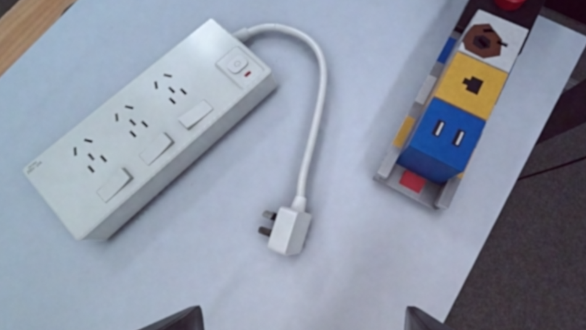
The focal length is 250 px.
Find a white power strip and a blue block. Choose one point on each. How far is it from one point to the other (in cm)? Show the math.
White power strip: pixel (166, 115), depth ≈ 22.0 cm
Blue block: pixel (446, 137), depth ≈ 18.4 cm
Gap in the image plane ≈ 23.3 cm
Depth gap = 22.0 − 18.4 = 3.6 cm
Straight-line distance = √(gap in the image plane² + depth gap²) = √(23.3² + 3.6²) = 23.6 cm
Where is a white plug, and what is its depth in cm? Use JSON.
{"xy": [289, 241], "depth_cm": 18.6}
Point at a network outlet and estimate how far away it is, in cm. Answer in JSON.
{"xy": [470, 81], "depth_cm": 19.3}
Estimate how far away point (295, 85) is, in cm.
25.5
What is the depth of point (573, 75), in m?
0.92
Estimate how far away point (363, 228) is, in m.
0.22
